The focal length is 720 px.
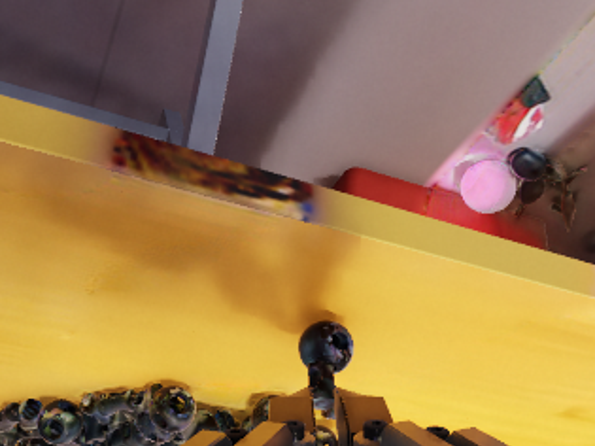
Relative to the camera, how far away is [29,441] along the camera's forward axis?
11.93 inches

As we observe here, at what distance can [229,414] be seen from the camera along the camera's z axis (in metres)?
0.29

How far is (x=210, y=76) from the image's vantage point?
0.53 meters

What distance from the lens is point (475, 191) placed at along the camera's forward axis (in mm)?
881

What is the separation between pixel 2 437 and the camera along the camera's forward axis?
29.9cm

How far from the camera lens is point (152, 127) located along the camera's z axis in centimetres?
75.7

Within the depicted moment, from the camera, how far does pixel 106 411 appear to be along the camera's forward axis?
0.904ft

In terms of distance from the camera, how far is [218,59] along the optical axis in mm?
537
